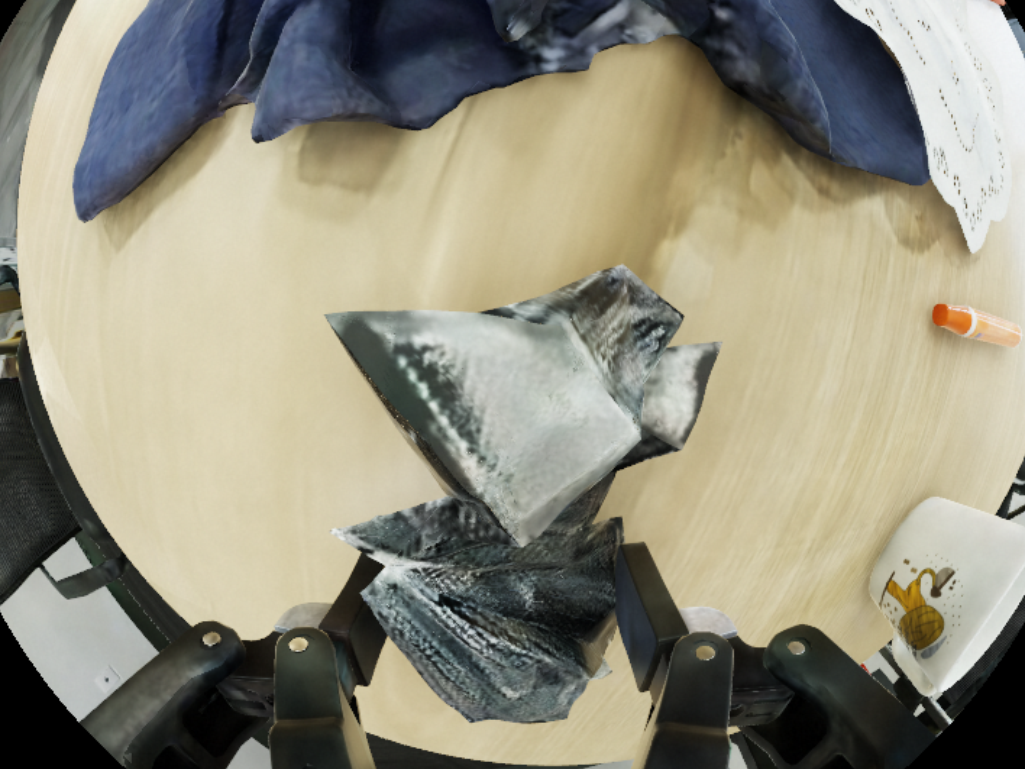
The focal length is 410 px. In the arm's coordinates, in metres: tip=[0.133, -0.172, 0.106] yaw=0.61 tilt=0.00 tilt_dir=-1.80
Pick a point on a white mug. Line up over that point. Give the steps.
White mug: at (891, 577)
Going straight down, the gripper lands at: (507, 512)
Offset right in the image: about 0.204 m
Offset up in the image: about -0.068 m
Image right, in the arm's axes = (cos(yaw), sin(yaw)) = (cos(0.61), sin(0.61)) = (0.820, 0.573)
Image up, in the arm's axes = (-sin(yaw), cos(yaw)) = (-0.573, 0.820)
Move = offset right * image right + offset up * image up = 0.204 * (0.820, 0.573) + (-0.068) * (-0.573, 0.820) = (0.206, 0.061) m
Goal = tip + move = (0.133, -0.172) + (0.206, 0.061) = (0.339, -0.111) m
Length of the move = sqrt(0.206^2 + 0.061^2) = 0.215 m
Lined up before moving (within 0.02 m)? 0.215 >= 0.02, so no
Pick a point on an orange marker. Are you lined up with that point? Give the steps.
Orange marker: at (973, 333)
Going straight down, the gripper lands at: (507, 512)
Offset right in the image: about 0.237 m
Offset up in the image: about 0.063 m
Image right, in the arm's axes = (cos(yaw), sin(yaw)) = (cos(0.61), sin(0.61)) = (0.820, 0.573)
Image up, in the arm's axes = (-sin(yaw), cos(yaw)) = (-0.573, 0.820)
Move = offset right * image right + offset up * image up = 0.237 * (0.820, 0.573) + 0.063 * (-0.573, 0.820) = (0.158, 0.187) m
Goal = tip + move = (0.133, -0.172) + (0.158, 0.187) = (0.291, 0.015) m
Length of the move = sqrt(0.158^2 + 0.187^2) = 0.245 m
Lined up (within 0.02 m)? 0.245 >= 0.02, so no
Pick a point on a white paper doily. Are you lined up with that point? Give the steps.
White paper doily: at (933, 135)
Going straight down, the gripper lands at: (507, 512)
Offset right in the image: about 0.192 m
Offset up in the image: about 0.155 m
Image right, in the arm's axes = (cos(yaw), sin(yaw)) = (cos(0.61), sin(0.61)) = (0.820, 0.573)
Image up, in the arm's axes = (-sin(yaw), cos(yaw)) = (-0.573, 0.820)
Move = offset right * image right + offset up * image up = 0.192 * (0.820, 0.573) + 0.155 * (-0.573, 0.820) = (0.069, 0.237) m
Goal = tip + move = (0.133, -0.172) + (0.069, 0.237) = (0.202, 0.065) m
Length of the move = sqrt(0.069^2 + 0.237^2) = 0.247 m
Lined up (within 0.02 m)? 0.247 >= 0.02, so no
